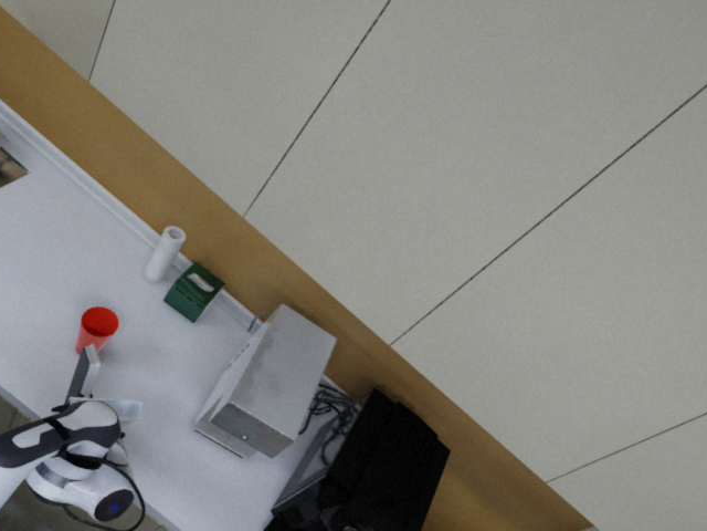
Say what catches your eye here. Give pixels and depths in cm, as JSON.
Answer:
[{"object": "dark grey rectangular slab", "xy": [88, 377], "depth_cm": 128.4}, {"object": "silver rectangular box", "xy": [241, 409], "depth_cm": 129.4}, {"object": "red cup", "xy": [92, 332], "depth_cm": 158.2}, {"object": "green tissue box", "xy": [185, 292], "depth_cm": 171.3}, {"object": "white paper towel roll", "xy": [160, 260], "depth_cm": 171.6}]

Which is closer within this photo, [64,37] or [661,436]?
[661,436]

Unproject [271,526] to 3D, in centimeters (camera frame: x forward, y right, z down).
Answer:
(153.2, -21.5, 68.1)

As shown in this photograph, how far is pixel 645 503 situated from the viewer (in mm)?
1176

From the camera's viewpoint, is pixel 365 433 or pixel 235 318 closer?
pixel 365 433

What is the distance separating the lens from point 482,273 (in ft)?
3.448

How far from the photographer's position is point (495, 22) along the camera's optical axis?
82.5 cm

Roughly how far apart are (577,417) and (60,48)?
1260 mm

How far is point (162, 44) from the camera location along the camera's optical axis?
3.534 ft

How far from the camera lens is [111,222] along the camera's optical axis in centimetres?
183.7

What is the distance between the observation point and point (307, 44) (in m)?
0.961

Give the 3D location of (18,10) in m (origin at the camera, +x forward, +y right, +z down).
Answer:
(1.173, -0.661, -0.503)

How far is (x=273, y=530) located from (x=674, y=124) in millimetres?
1324

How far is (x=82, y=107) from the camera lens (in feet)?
5.590

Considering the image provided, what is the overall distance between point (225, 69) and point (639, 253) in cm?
77.1

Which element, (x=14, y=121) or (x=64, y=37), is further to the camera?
(x=14, y=121)

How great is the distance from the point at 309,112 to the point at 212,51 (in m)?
0.206

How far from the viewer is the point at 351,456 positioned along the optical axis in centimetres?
144.6
